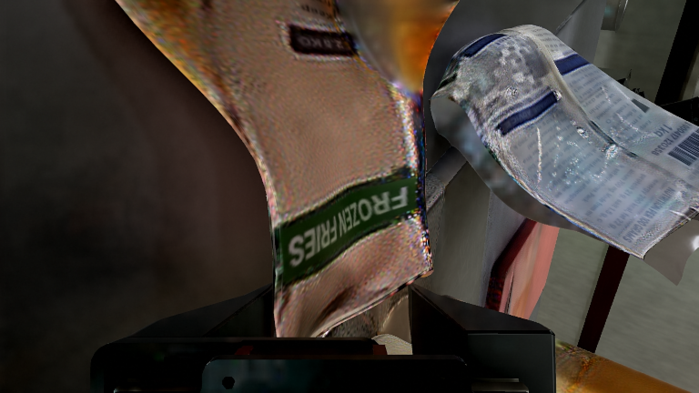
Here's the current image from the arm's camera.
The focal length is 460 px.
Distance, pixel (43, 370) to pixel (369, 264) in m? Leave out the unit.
0.133
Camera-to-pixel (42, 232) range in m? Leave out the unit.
0.127
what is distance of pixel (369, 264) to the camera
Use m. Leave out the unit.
0.222
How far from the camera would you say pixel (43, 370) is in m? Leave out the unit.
0.138
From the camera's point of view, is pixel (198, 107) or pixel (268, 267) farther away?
pixel (268, 267)
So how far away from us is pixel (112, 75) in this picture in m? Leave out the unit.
0.131
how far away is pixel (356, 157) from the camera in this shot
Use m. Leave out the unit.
0.212
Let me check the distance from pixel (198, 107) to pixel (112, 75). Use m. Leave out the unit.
0.032
